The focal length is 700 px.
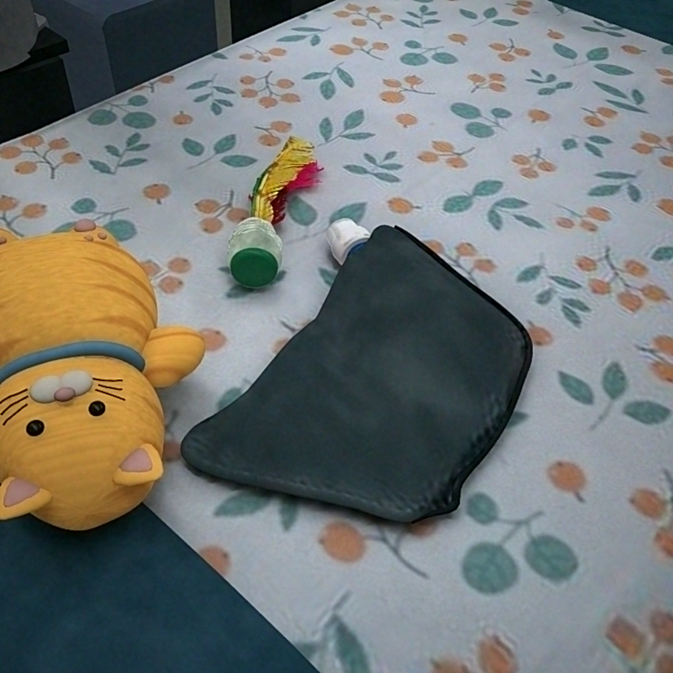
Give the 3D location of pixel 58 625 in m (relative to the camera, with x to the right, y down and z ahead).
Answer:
(-0.149, 0.155, 0.375)

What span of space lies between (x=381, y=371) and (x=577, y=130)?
43.2 centimetres

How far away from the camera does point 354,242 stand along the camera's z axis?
0.554 m

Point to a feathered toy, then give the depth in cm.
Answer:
(256, 234), 54.4 cm

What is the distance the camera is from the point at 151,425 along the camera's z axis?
40.0 centimetres

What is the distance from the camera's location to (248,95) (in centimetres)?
76.1

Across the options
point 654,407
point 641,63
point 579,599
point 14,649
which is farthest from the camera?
point 641,63

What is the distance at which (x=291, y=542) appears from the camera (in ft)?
1.358

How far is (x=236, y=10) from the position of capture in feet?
3.602

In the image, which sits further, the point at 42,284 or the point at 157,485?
the point at 157,485

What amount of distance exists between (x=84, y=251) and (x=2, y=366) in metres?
0.085

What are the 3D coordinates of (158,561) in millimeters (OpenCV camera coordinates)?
(-102, 129, 402)

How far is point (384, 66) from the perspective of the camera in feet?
2.701

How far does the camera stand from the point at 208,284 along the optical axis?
558 millimetres

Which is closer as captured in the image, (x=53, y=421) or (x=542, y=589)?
(x=53, y=421)

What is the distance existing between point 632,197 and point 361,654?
1.649 feet

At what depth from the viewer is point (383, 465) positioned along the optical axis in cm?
44.0

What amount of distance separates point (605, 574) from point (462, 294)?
0.703 ft

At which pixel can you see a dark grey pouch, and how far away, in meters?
(441, 364), 0.473 meters
